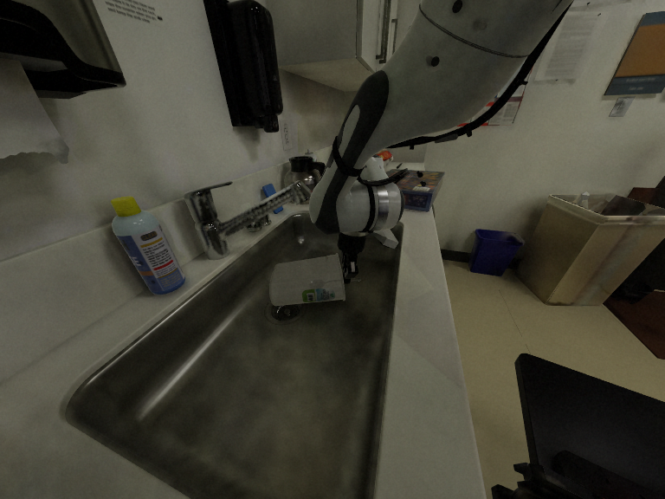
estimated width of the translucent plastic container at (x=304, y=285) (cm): 19.8
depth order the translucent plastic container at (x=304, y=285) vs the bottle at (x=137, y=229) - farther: translucent plastic container
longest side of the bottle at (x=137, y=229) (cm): 16.6
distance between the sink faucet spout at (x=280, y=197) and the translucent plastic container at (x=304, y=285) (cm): 23.3
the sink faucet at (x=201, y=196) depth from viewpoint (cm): 48.0
